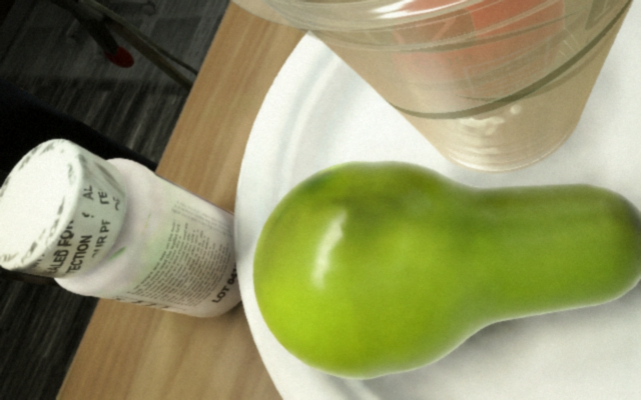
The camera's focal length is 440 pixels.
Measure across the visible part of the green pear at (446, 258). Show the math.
Real size ≈ 4.4 cm
Endpoints: (446, 176), (446, 355)
Size in pixels = 355 - 176 = 179 px
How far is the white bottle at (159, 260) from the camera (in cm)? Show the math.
Real size ≈ 4.3 cm
Endpoints: (140, 304), (190, 191)
Size in pixels = √((190 - 140)² + (304 - 191)²) = 124 px
Depth = focal length × real size / size in pixels = 440 × 4.3 / 124 = 15.3 cm
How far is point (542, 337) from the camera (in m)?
0.131
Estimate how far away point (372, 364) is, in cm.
10.3
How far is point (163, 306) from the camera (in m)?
0.160
